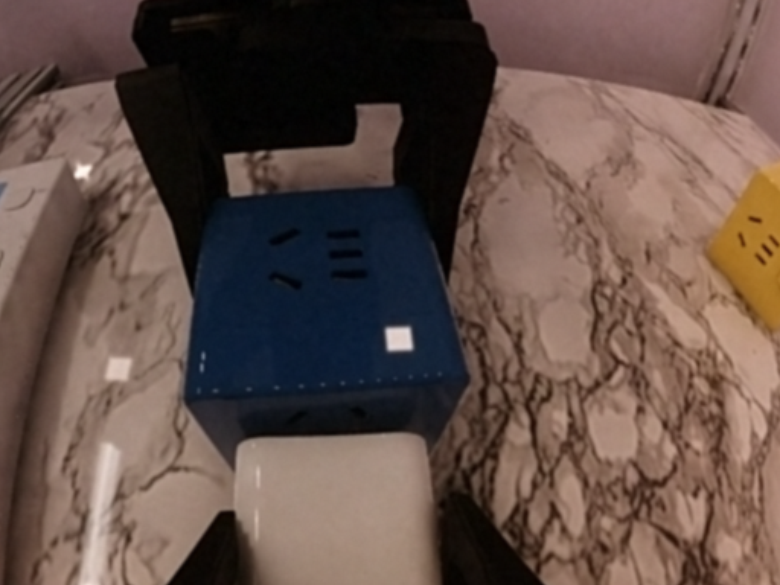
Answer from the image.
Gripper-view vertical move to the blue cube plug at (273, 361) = up
